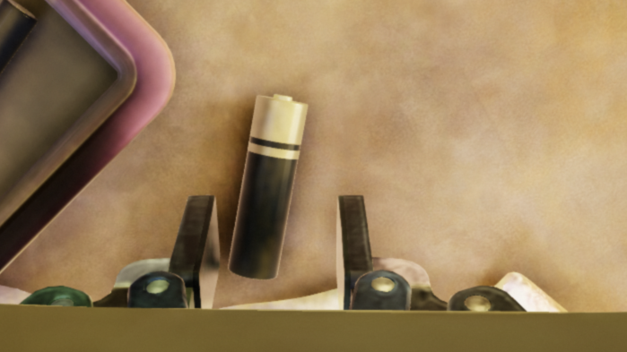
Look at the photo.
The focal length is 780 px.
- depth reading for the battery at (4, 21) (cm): 20
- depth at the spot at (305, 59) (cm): 22
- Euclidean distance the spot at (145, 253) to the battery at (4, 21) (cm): 7
